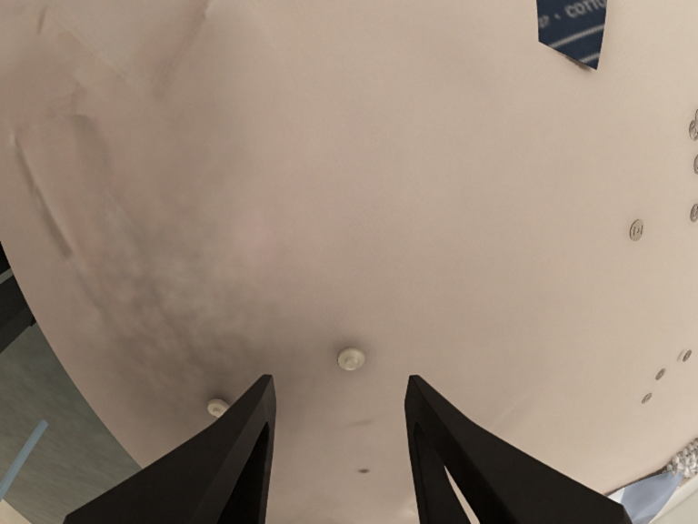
is pixel x=128, y=409 closer than 30 cm to the camera
(yes/no)
Answer:
yes
is the off-white disc near x=352, y=354 closer than 7 cm to the camera
(yes/no)
Answer:
no
is pixel x=574, y=463 closer than 10 cm to the camera
(yes/no)
Answer:
no
is pixel x=96, y=339 closer than 40 cm to the camera
(yes/no)
Answer:
yes
is pixel x=298, y=108 closer than 20 cm to the camera
(yes/no)
Answer:
yes
is pixel x=326, y=358 closer than 30 cm to the camera
(yes/no)
Answer:
yes
